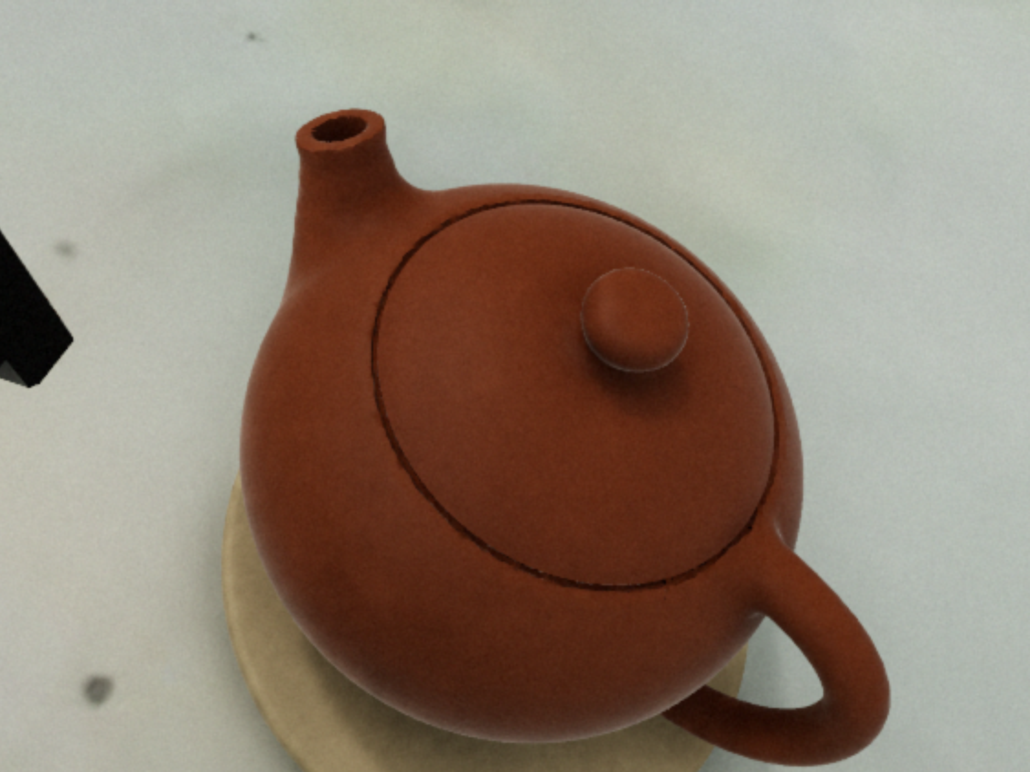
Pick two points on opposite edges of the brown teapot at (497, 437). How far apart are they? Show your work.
Actual size ~ 7.8 cm
Endpoints: (247, 389), (802, 497)
Size in pixels = sqrt((802 - 247)**2 + (497 - 389)**2) = 565 px
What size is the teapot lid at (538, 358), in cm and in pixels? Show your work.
Actual size ~ 5.6 cm
Endpoints: (424, 244), (725, 545)
Size in pixels = sqrt((725 - 424)**2 + (545 - 244)**2) = 426 px
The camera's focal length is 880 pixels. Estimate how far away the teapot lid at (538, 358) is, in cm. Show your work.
Distance from the camera = focal length * actual size / size in pixels = 880 * 5.6 / 426 = 11.6 cm
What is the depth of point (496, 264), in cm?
11.6
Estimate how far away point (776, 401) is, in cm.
12.6
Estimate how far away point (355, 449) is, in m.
0.108
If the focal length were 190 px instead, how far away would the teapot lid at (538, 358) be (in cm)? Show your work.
Distance from the camera = focal length * actual size / size in pixels = 190 * 5.6 / 426 = 2.5 cm
